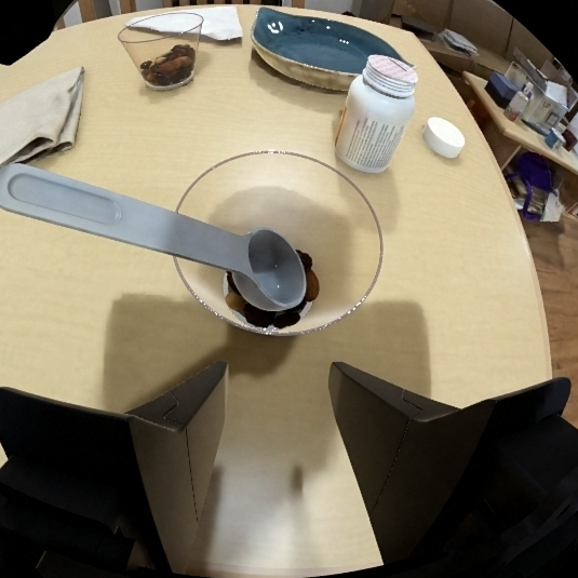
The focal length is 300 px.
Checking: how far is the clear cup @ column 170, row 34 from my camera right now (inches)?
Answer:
9.0
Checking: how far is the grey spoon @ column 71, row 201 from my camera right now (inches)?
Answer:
3.0
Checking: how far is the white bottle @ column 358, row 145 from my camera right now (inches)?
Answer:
8.0
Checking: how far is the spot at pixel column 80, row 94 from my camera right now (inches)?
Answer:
9.2
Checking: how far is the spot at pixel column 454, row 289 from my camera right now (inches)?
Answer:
7.9
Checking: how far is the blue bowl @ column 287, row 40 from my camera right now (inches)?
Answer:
11.5
